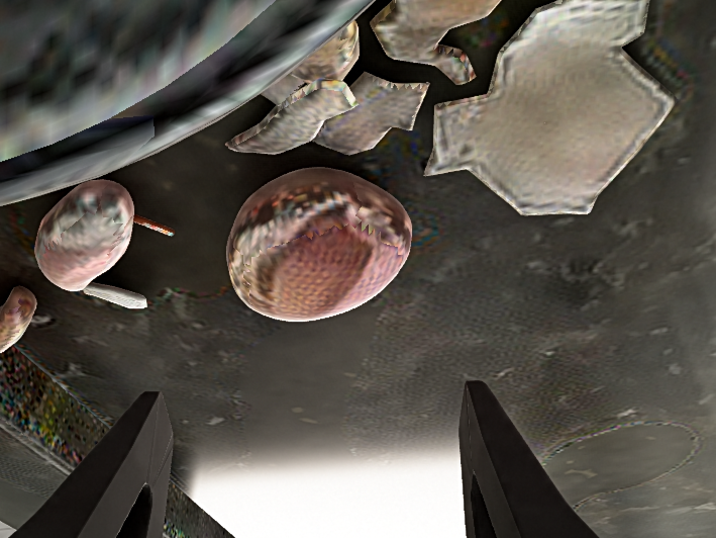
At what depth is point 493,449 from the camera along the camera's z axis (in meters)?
0.102

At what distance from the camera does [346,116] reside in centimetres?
13.1

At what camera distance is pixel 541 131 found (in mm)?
136

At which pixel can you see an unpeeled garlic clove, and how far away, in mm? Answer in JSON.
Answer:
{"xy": [92, 240], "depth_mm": 142}

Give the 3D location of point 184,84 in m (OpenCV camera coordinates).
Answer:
(-0.006, -0.007, 0.027)

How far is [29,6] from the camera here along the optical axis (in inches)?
1.26

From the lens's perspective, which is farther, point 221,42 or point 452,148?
point 452,148

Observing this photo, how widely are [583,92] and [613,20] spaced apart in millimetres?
17

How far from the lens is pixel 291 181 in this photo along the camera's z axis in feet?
0.450

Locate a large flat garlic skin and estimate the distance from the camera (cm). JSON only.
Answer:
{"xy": [573, 124], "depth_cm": 13.4}

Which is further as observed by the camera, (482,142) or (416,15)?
(482,142)

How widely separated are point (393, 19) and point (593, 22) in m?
0.032

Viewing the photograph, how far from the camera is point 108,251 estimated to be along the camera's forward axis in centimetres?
14.6

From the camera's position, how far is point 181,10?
2.7cm

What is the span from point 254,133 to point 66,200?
41 millimetres

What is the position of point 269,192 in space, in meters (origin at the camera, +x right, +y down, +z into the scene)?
(-0.017, -0.014, 0.137)

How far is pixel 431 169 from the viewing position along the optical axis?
135 millimetres

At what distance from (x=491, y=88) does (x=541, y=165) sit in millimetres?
20

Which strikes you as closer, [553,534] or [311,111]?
[553,534]
